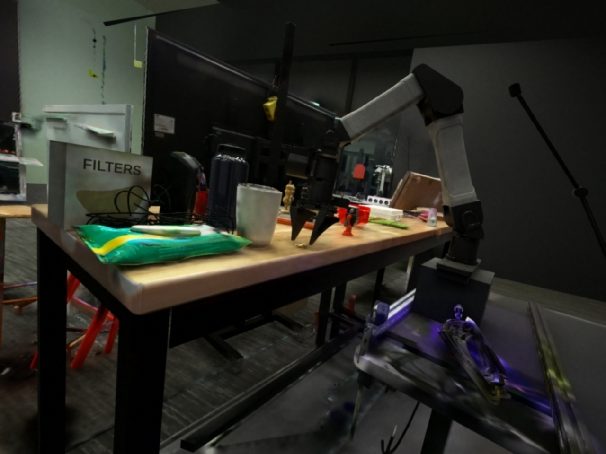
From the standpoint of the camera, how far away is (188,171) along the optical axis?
608 mm

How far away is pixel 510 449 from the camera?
37.8cm

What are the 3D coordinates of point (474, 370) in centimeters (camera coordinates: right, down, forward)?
(28.0, 23.5, 46.4)

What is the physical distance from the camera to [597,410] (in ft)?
1.48

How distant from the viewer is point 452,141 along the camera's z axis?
2.055 feet

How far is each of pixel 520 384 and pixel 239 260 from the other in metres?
0.51

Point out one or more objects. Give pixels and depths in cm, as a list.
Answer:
- black cable (129, 191): 45.1 cm
- white cup (258, 198): 56.1 cm

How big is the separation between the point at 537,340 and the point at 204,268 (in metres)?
0.72

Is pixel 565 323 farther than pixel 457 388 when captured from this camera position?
Yes

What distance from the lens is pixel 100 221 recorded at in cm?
54.9

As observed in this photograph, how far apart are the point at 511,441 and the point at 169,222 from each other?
665 mm

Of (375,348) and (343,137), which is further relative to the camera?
(343,137)

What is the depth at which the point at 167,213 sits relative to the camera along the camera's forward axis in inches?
21.75

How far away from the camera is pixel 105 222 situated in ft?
1.85

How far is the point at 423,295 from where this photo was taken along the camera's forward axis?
0.67m

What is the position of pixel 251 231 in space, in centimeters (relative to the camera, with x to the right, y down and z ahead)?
(-10.5, 0.8, 57.5)

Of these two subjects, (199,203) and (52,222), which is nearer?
(52,222)

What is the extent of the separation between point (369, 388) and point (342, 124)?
21.53 inches
